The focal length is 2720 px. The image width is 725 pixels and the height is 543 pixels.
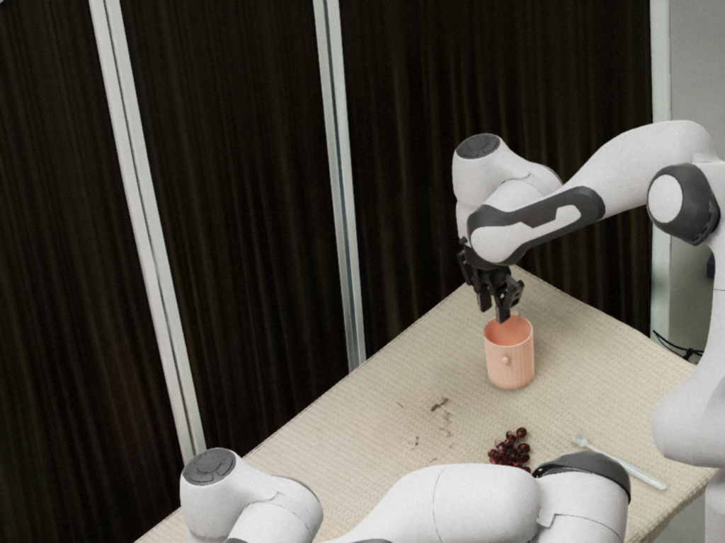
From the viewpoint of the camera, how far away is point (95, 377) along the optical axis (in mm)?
4111

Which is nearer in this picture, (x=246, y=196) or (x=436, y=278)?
(x=246, y=196)

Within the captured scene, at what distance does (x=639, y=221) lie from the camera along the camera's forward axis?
4994mm

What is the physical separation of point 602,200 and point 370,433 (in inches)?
25.11

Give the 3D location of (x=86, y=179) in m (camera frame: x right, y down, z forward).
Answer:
(-0.399, -0.134, 3.931)

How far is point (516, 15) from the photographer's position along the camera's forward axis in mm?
4535

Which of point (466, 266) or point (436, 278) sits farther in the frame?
point (436, 278)

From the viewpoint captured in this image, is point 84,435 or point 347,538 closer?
point 347,538

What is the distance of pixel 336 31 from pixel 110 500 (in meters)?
0.822

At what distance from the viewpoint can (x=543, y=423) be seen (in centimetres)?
432.8

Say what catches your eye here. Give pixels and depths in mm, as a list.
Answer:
- pink container (515,364): 4353 mm
- thin pale stick (656,482): 4198 mm

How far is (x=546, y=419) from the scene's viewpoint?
4333 millimetres

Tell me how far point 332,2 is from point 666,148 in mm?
679

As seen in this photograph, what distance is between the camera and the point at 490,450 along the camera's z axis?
13.902 feet

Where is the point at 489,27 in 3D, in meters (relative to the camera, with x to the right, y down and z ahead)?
(0.211, -0.405, 4.513)

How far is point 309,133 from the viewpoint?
441.0cm

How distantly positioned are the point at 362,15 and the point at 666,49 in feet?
2.199

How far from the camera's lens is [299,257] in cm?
453.1
